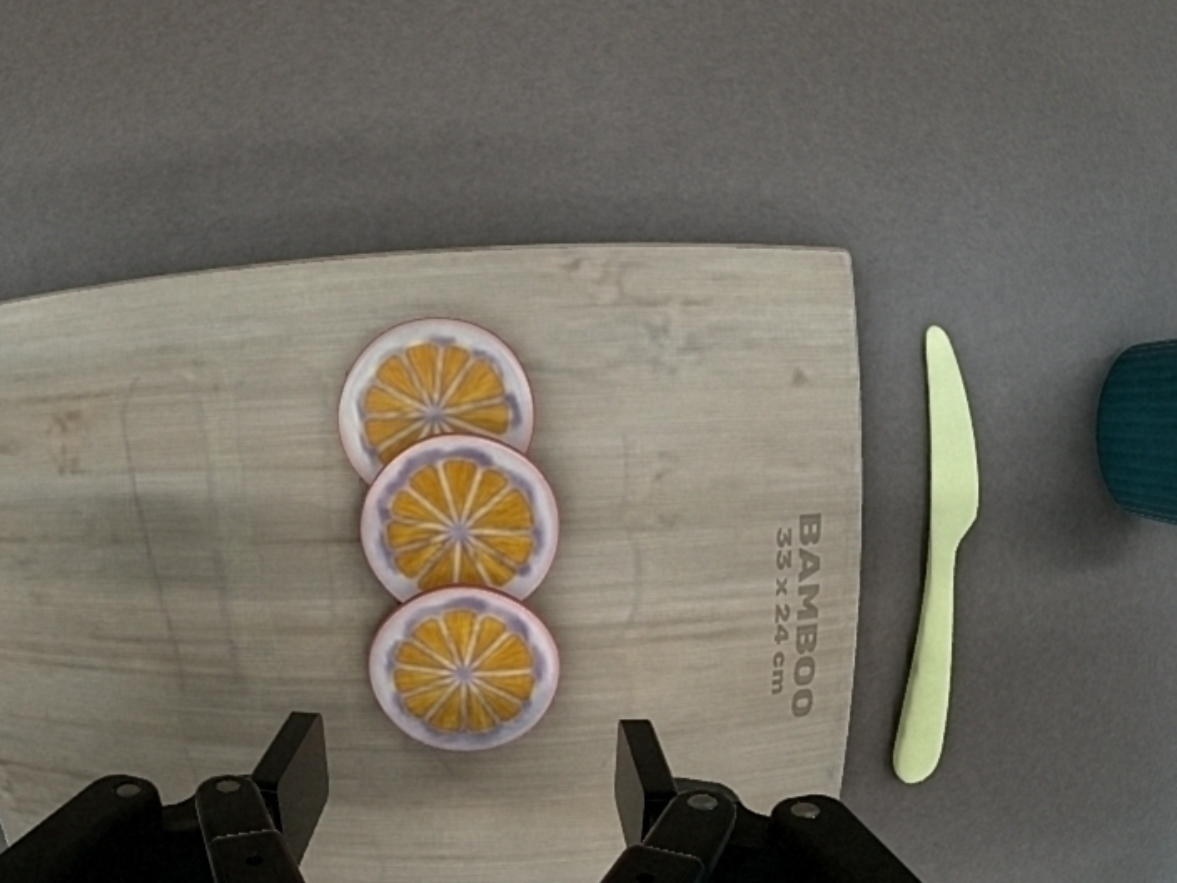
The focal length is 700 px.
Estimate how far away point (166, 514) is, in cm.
19.8
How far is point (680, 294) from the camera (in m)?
0.199
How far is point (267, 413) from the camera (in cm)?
19.7
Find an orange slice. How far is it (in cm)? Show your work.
Location: (433, 675)
Endpoints: (368, 666), (560, 666)
Size in the image = 560 - 368 = 192 px
Physical size ≈ 5.6 cm
Depth = focal length × physical size / size in the image = 700 × 5.6 / 192 = 20.4 cm
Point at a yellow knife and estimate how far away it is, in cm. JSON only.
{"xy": [959, 466], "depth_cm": 21.8}
